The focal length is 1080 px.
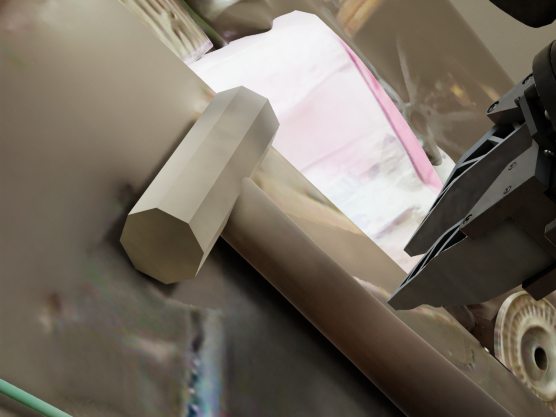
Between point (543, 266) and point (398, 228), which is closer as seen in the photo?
point (543, 266)

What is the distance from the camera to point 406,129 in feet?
4.863

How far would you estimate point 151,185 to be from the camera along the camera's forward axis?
0.428 meters

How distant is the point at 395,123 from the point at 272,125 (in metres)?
1.003

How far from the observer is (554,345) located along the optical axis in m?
1.707

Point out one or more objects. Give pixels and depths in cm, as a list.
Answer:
- green screwdriver (31, 402): 34.6 cm
- hammer (211, 163): 43.8 cm

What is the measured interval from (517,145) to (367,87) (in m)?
1.071

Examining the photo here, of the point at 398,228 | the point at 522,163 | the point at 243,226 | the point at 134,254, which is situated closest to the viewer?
the point at 522,163

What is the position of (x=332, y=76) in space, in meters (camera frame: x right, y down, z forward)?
(0.073, -0.177, 1.448)

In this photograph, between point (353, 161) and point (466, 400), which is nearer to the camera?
point (466, 400)

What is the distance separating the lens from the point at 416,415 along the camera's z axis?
0.465 meters

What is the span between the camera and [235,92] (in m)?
0.486

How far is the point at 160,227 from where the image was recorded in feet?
1.343

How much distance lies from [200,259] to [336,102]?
3.463 feet

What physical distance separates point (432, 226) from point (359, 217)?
1.014 meters

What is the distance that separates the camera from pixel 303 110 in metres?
1.427

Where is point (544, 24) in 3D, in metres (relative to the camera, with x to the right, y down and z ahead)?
(0.083, -0.058, 0.338)

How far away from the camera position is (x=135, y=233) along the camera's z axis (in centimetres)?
41.4
